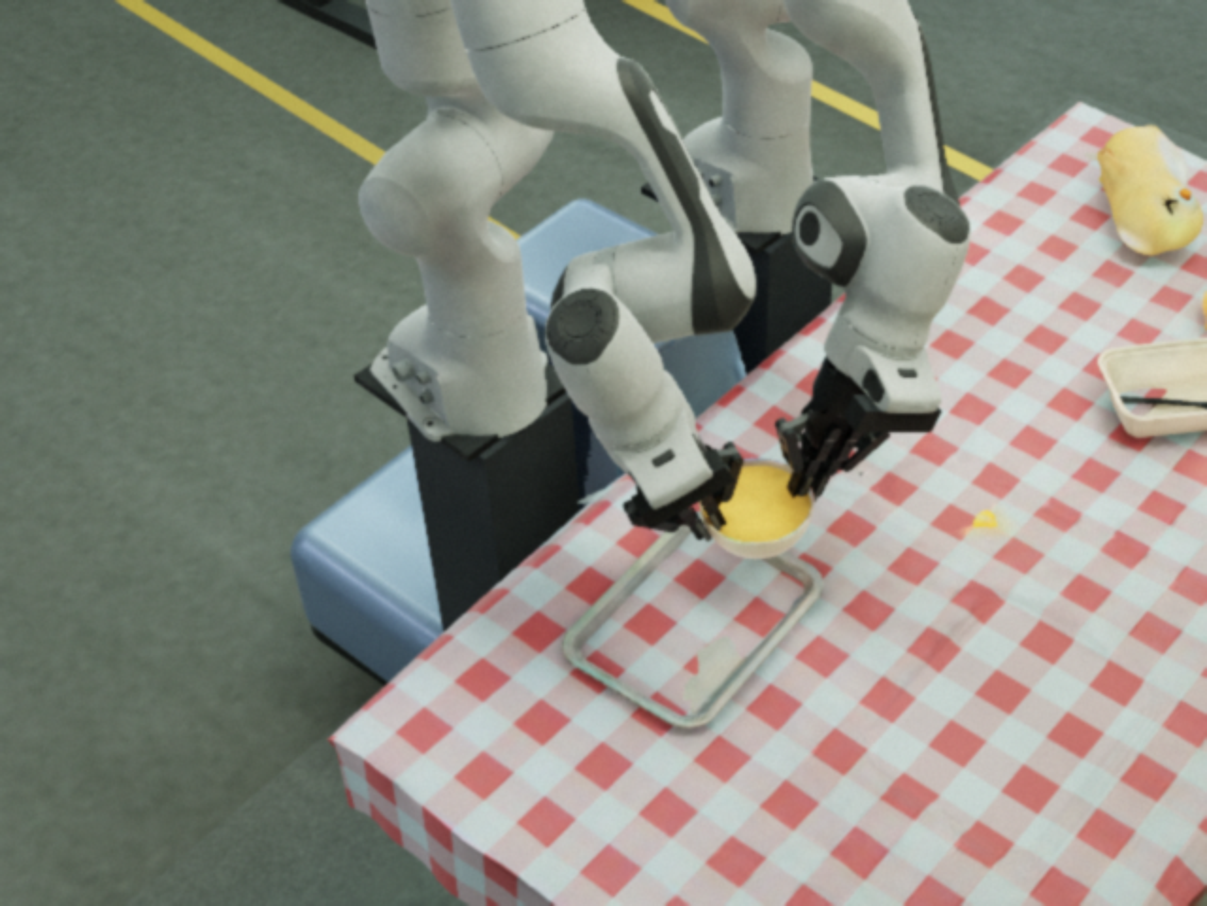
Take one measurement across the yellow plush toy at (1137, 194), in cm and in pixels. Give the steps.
True size ≈ 10.1 cm
Endpoints: (1111, 206), (1187, 174)
Apparent size = √((1187 - 1111)² + (206 - 174)²) = 82 px
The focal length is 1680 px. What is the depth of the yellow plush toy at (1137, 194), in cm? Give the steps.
Distance from the camera = focal length · true size / apparent size = 1680 · 10.1 / 82 = 206.9 cm
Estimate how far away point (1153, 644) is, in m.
1.688
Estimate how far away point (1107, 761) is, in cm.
159.3
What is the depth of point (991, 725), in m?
1.629
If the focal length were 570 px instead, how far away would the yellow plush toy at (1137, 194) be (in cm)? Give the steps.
Distance from the camera = focal length · true size / apparent size = 570 · 10.1 / 82 = 70.2 cm
